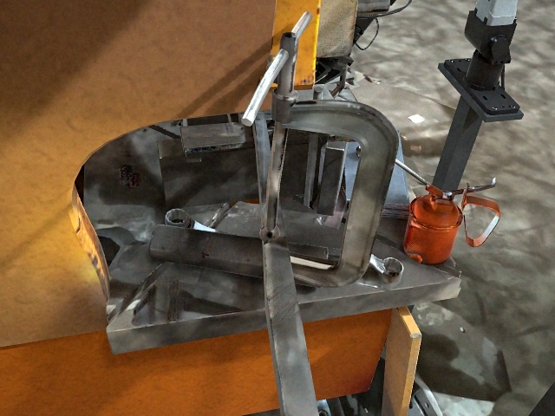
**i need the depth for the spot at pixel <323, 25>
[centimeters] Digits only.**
66.7

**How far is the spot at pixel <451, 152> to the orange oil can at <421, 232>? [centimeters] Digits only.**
52.7

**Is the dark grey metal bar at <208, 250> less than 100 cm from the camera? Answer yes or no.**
yes

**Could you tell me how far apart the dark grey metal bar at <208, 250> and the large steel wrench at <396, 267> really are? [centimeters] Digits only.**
26.0

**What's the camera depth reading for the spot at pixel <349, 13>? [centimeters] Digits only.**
66.5

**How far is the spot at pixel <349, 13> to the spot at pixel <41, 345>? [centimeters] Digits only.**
58.0

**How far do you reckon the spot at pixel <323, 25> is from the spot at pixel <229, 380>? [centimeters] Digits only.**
57.3

